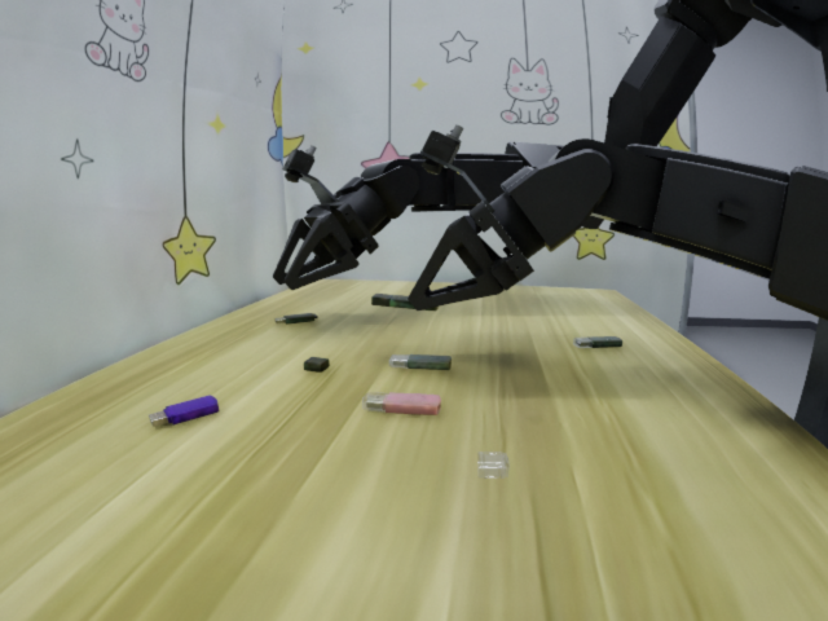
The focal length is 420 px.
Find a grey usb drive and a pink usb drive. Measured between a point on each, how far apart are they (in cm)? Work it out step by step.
Grey usb drive: at (428, 365), depth ≈ 35.3 cm
Pink usb drive: at (434, 403), depth ≈ 27.5 cm
Offset across the image ≈ 1.5 cm
Depth offset = 35.3 - 27.5 = 7.8 cm
Distance = √(offset across the image² + depth offset²) = √(1.5² + 7.8²) = 7.9 cm
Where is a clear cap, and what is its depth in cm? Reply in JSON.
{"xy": [494, 459], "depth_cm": 20.8}
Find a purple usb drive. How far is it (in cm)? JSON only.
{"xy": [174, 418], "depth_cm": 24.1}
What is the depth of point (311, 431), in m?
0.250
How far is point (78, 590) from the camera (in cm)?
10.1
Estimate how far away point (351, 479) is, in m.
0.202
